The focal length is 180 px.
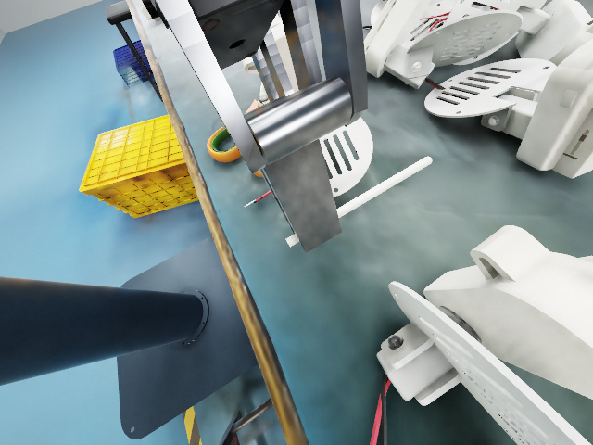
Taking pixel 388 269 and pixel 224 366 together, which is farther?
pixel 224 366

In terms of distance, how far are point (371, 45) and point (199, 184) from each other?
22.8cm

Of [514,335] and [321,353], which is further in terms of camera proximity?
[321,353]

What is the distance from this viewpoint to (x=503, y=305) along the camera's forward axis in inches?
2.21

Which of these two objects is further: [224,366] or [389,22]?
[224,366]

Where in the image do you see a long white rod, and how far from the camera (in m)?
(427, 160), 0.109 m

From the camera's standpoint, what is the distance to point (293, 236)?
0.10m

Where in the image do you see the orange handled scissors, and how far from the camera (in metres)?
[227,158], 0.179 metres

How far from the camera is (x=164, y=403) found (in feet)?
1.89

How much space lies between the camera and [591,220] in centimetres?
12.4

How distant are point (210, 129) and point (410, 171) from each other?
0.21 meters

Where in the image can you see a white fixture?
(466, 314)

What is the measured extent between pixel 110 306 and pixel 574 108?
65.7 cm

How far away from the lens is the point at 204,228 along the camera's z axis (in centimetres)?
111.8

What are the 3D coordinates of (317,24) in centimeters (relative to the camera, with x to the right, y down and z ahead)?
(3.4, -32.6, 29.7)

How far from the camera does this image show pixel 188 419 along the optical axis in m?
0.74

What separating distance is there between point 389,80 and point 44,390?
5.672 ft

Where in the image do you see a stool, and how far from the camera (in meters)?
(233, 439), 0.626 meters

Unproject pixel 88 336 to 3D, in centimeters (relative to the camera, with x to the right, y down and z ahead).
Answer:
(-38.6, 21.0, 33.4)

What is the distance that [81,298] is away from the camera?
1.105 ft

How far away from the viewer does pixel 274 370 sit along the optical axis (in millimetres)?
110
